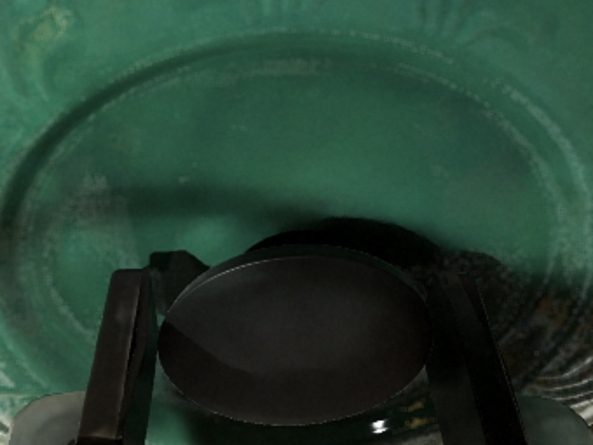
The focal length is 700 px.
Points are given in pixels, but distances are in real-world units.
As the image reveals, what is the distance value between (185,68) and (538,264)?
0.279ft

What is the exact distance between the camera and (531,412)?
0.384 feet

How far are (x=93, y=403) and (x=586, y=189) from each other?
0.093m

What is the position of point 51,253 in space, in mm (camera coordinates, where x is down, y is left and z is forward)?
(7, 51, 142)

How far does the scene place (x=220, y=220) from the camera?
0.450 ft

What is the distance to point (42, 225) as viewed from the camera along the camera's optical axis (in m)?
0.136

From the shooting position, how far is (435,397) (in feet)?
0.451

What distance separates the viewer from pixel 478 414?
0.372ft

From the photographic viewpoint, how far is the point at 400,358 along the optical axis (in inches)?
5.39

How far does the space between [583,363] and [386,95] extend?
0.086m

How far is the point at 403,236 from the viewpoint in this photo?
143 millimetres

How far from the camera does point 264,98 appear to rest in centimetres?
12.0

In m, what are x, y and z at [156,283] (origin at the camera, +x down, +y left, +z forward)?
(0.013, 0.030, 0.148)

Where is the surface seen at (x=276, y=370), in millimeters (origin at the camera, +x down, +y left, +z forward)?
(29, 4, 137)

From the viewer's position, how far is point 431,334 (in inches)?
5.22
